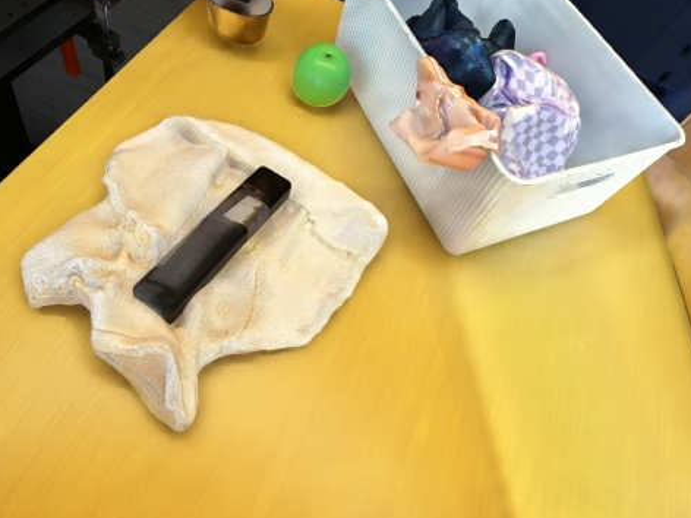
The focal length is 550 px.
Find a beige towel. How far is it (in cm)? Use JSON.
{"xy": [85, 250], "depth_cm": 50.1}
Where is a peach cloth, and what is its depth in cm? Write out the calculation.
Location: (454, 148)
Opposite edges: (415, 156), (468, 98)
Size in the image = sqrt((468 - 415)^2 + (156 - 98)^2) = 79 px
Physical size: about 8.0 cm
Depth = focal length * physical size / size in the image = 550 * 8.0 / 79 = 55.7 cm
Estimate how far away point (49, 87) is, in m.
1.540
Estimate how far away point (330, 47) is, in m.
0.704
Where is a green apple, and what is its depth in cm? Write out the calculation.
Location: (314, 69)
Opposite edges: (321, 42), (321, 106)
Size in the image = 106 - 42 = 64 px
Physical size: about 8.0 cm
Depth = focal length * physical size / size in the image = 550 * 8.0 / 64 = 68.8 cm
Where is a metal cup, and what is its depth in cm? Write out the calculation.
Location: (226, 12)
Opposite edges: (206, 1), (269, 22)
Size in the image = sqrt((269 - 206)^2 + (22 - 1)^2) = 66 px
Physical size: about 8.3 cm
Depth = focal length * physical size / size in the image = 550 * 8.3 / 66 = 69.2 cm
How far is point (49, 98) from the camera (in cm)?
151.9
